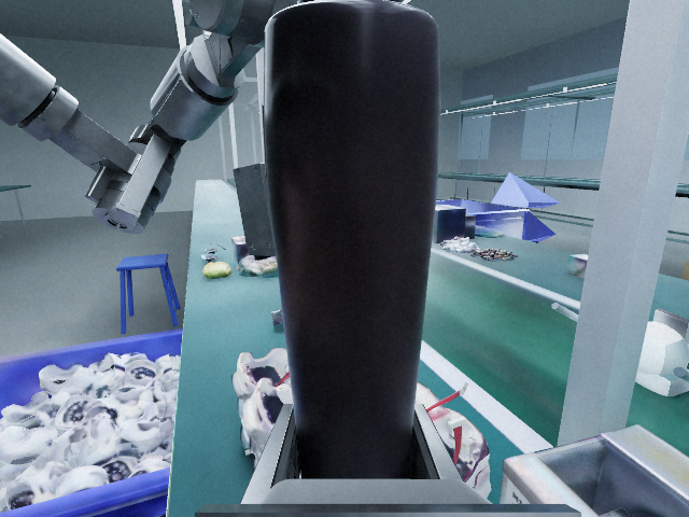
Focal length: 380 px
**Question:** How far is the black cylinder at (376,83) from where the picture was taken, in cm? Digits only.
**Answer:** 7.3

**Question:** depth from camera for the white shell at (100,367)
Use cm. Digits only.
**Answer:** 92.0

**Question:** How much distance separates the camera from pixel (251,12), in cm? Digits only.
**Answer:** 31.6

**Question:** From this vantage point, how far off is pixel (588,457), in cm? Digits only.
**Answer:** 28.2

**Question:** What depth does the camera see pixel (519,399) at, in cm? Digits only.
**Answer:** 57.4

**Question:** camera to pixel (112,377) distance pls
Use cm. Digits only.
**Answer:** 89.8

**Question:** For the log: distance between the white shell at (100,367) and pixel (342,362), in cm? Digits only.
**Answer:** 104.3

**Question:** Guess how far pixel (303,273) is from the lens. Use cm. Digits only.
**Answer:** 8.8

